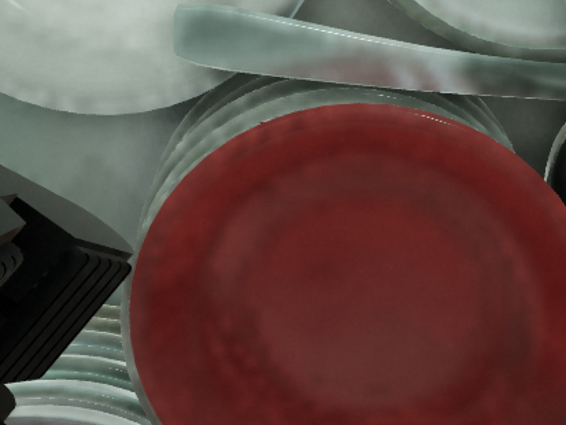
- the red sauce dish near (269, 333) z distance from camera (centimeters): 16
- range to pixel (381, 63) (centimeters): 13
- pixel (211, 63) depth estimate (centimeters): 13
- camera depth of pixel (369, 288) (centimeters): 15
